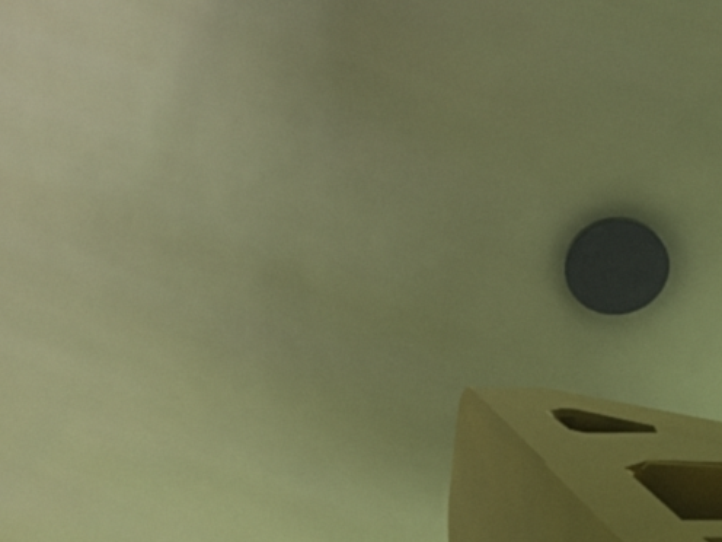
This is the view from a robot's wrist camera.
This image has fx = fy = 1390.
is the camera less than 200 mm away from the dark round disc at pixel (604,274)
Write 1 for yes and 0 for no. Answer: 0
How far off is the spot at (342,137) from whoever took this picture? Answer: About 263 mm
Is the spot at (128,369) more distant from the camera than 400 mm? Write 1 for yes and 0 for no. Answer: 0
Please determine how far apart the spot at (165,22) and the spot at (716,230) are. Answer: About 110 mm
